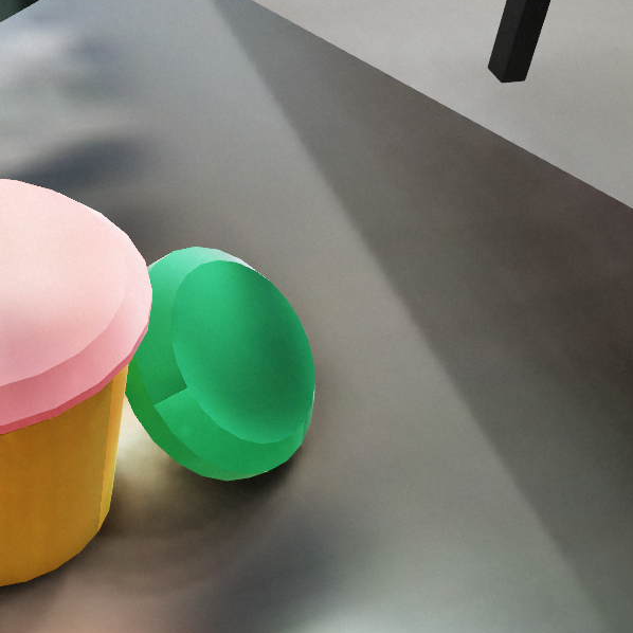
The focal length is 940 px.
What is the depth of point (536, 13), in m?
1.494
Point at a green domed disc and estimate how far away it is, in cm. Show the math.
Position in the image: (257, 381)
Edge pixels: (203, 476), (245, 262)
Size in the image = √((245 − 203)² + (476 − 262)²) = 218 px
True size ≈ 4.9 cm
Distance from the camera = focal length × true size ÷ size in the image = 940 × 4.9 ÷ 218 = 21.1 cm
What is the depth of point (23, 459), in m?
0.153
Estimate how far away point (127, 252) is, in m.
0.165
